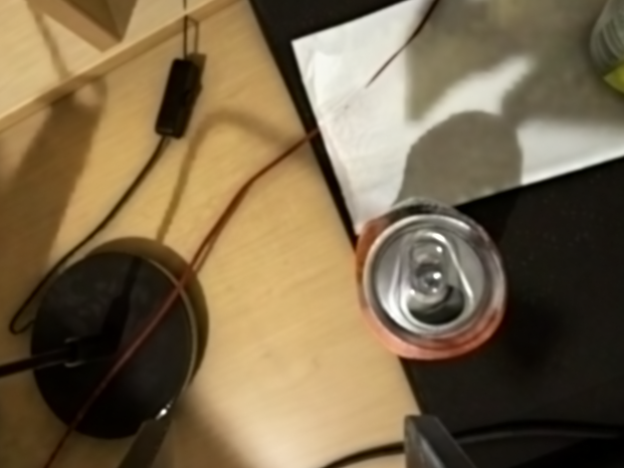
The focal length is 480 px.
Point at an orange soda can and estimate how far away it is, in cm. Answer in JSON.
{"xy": [432, 295], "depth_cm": 19.6}
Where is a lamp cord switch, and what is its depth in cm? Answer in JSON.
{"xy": [171, 129], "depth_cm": 34.6}
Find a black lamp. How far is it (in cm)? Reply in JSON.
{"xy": [121, 286], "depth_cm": 33.4}
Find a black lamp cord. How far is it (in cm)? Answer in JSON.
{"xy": [127, 194], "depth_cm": 35.8}
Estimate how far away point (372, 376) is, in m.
0.31
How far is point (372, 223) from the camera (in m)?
0.22
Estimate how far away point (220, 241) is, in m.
0.34
